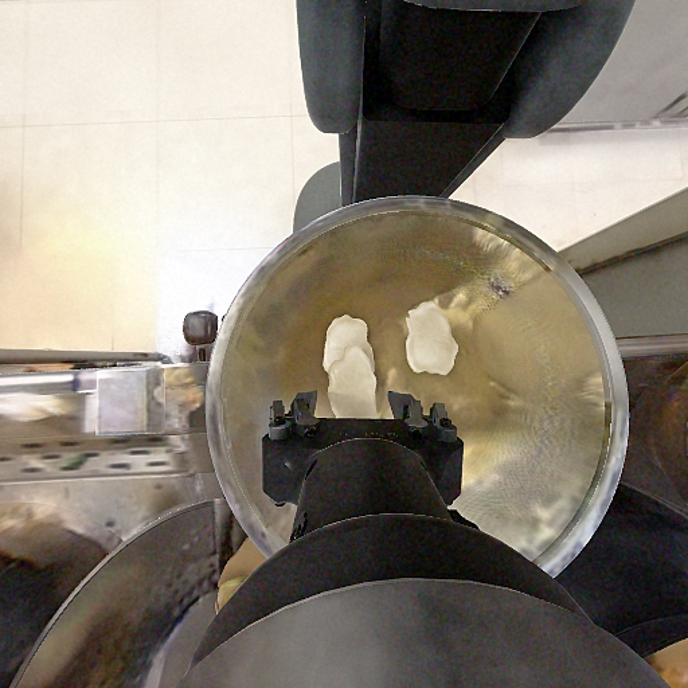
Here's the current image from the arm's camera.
Question: How far back from the lens is the battered slice near (359, 403)?
Answer: The camera is 243mm from the battered slice near (359, 403).

Question: How far back from the lens is the spot at pixel (135, 556)?
Answer: The camera is 259mm from the spot at pixel (135, 556).

Question: How far back from the lens is the spot at pixel (157, 609)?
Answer: The camera is 282mm from the spot at pixel (157, 609).

Question: How far back from the lens is the spot at pixel (501, 331)?
Answer: The camera is 248mm from the spot at pixel (501, 331).

